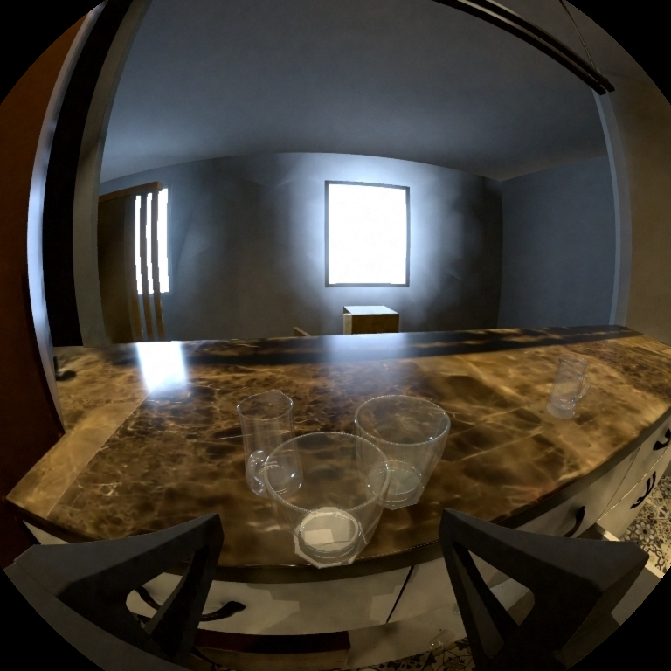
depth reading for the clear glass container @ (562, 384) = 30.8 cm.
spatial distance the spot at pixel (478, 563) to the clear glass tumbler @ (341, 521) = 22.6 cm.
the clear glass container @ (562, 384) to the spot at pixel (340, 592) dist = 38.3 cm.
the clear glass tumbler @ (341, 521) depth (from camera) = 12.5 cm.
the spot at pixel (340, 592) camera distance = 17.9 cm.
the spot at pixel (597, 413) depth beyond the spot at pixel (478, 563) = 9.8 cm.
